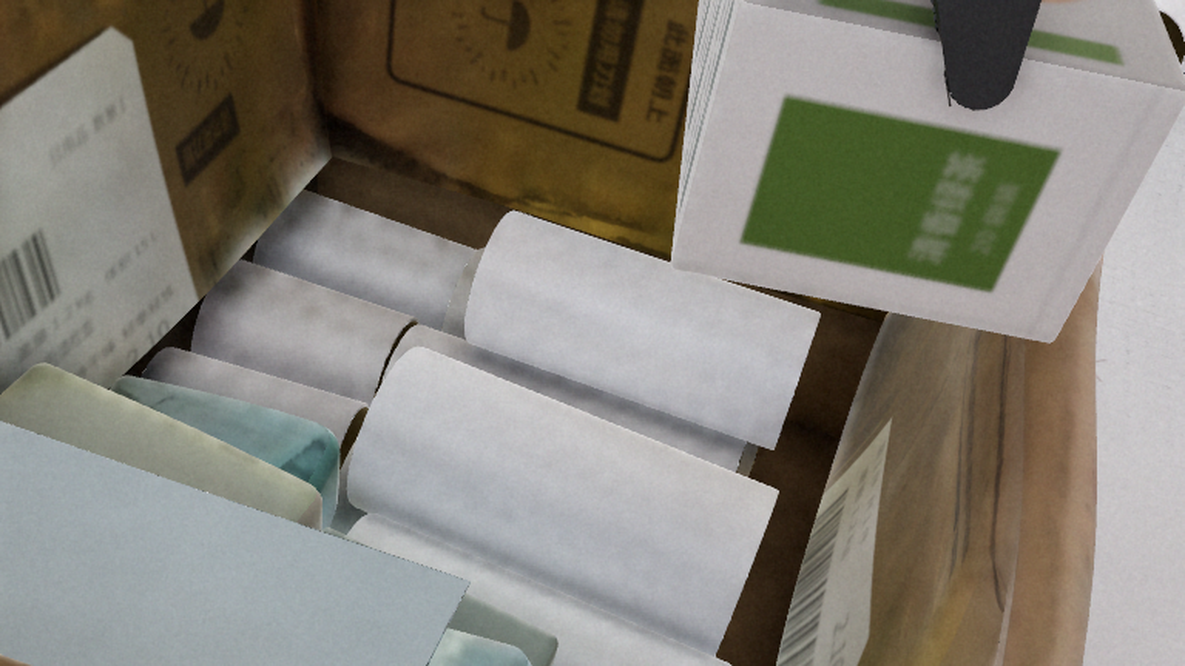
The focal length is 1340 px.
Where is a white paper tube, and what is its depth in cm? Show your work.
Pixel: (593, 307)
Opposite edges: (475, 274), (797, 381)
Size in pixels = sqrt((797 - 475)**2 + (381 - 274)**2) = 339 px
Actual size ~ 9.9 cm
Distance from the camera = focal length * actual size / size in pixels = 1340 * 9.9 / 339 = 39.1 cm
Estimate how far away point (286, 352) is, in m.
0.416
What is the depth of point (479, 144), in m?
0.431
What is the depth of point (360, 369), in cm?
41.3
